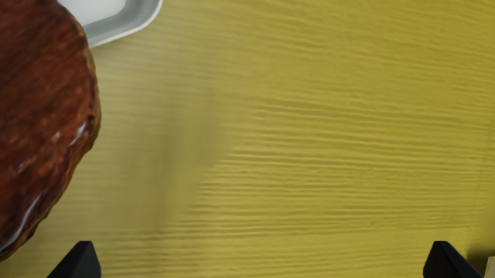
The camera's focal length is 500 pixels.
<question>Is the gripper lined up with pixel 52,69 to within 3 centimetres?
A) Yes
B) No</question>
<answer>B</answer>
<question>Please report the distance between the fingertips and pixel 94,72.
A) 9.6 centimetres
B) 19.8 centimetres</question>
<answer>A</answer>
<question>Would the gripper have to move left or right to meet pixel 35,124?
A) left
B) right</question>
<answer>A</answer>
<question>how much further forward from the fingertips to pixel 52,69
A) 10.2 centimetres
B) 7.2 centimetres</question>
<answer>B</answer>
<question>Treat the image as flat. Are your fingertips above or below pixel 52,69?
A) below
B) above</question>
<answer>A</answer>
